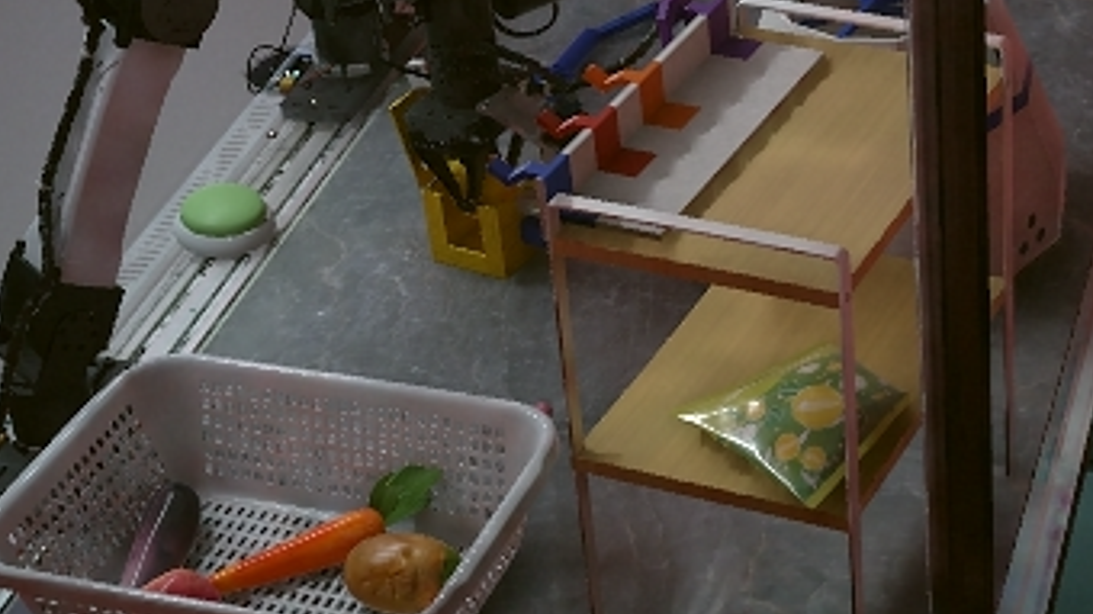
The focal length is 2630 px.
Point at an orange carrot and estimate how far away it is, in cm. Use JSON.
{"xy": [387, 512], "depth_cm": 191.2}
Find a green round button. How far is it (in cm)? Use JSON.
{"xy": [207, 220], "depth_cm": 225.9}
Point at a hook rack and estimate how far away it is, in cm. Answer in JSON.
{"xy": [660, 155], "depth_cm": 170.7}
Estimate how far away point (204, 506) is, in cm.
196.8
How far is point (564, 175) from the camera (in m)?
1.654
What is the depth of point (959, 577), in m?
1.522
